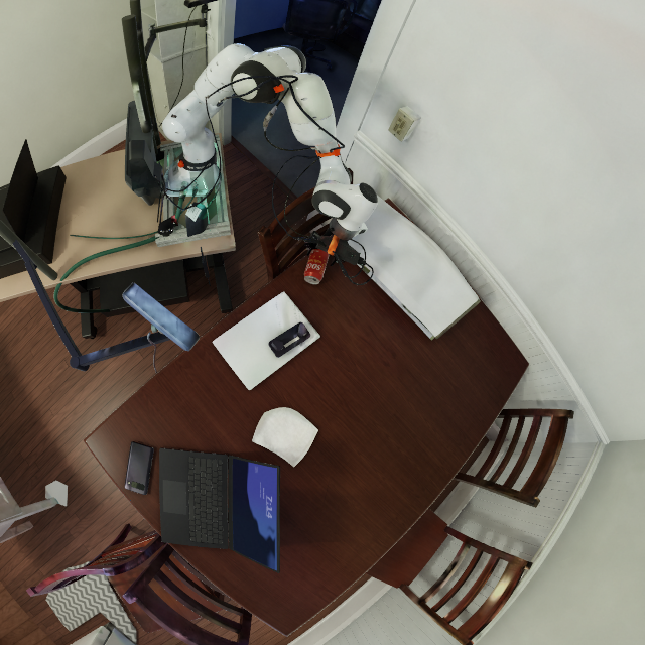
What's the actual width of the white napkin @ x=272, y=429?
Options: 9.9 inches | 7.1 inches | 5.0 inches | 3.6 inches
7.1 inches

Width across the white rectangular mat @ x=248, y=362, please.
Options: 1.8 inches | 3.8 inches | 7.8 inches
7.8 inches

Longest visible extent of the white rectangular mat @ x=248, y=362?
Options: 11.7 inches | 6.5 inches
11.7 inches

